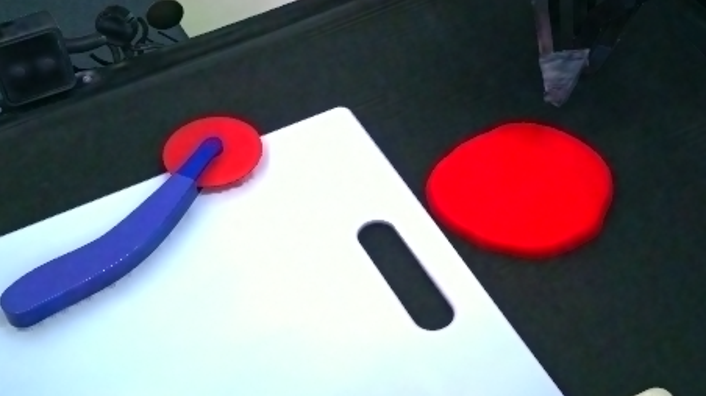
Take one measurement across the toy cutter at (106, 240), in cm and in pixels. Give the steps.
Physical span ≈ 18.2 cm
Endpoints: (8, 322), (246, 124)
Apparent span = √((246 − 8)² + (322 − 124)²) = 310 px
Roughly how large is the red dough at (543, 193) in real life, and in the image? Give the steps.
Physical span ≈ 10.4 cm
Endpoints: (432, 170), (609, 207)
Apparent span = √((609 − 432)² + (207 − 170)²) = 181 px
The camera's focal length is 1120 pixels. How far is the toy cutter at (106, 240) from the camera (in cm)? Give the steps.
Distance = focal length × physical span ÷ apparent span = 1120 × 18.2 ÷ 310 = 65.8 cm
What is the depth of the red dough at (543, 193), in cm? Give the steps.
Distance = focal length × physical span ÷ apparent span = 1120 × 10.4 ÷ 181 = 64.4 cm
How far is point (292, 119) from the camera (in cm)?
70.5
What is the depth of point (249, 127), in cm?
68.0
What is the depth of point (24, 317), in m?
0.581
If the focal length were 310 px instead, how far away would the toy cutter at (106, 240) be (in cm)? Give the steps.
Distance = focal length × physical span ÷ apparent span = 310 × 18.2 ÷ 310 = 18.2 cm
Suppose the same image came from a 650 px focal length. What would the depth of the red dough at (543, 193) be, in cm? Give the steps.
Distance = focal length × physical span ÷ apparent span = 650 × 10.4 ÷ 181 = 37.3 cm
